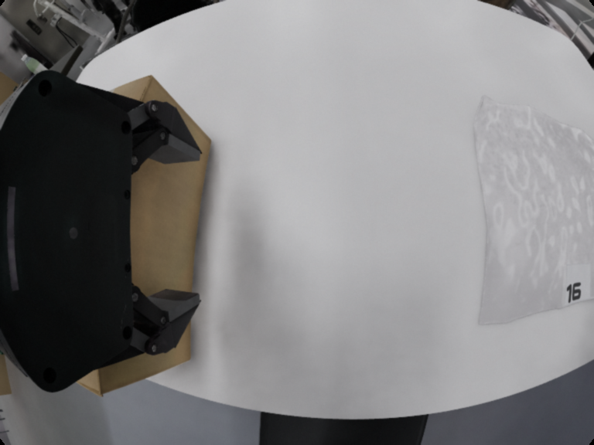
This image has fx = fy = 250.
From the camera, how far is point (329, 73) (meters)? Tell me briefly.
Depth: 0.241 m.
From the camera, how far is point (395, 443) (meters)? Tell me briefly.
Depth: 0.564 m.
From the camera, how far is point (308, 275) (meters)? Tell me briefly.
Depth: 0.193 m.
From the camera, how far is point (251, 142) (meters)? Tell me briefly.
Depth: 0.232 m.
